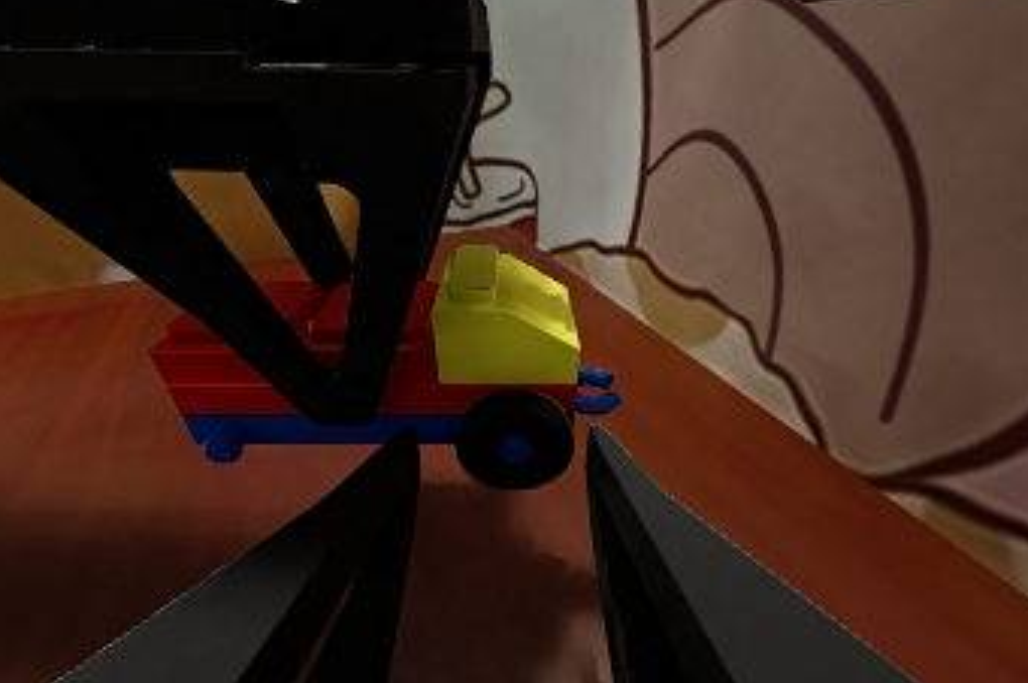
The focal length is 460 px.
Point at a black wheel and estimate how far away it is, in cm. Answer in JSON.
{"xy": [521, 409], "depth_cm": 9.9}
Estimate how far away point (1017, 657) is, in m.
0.157
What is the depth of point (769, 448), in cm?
23.8
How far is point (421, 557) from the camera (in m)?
0.188
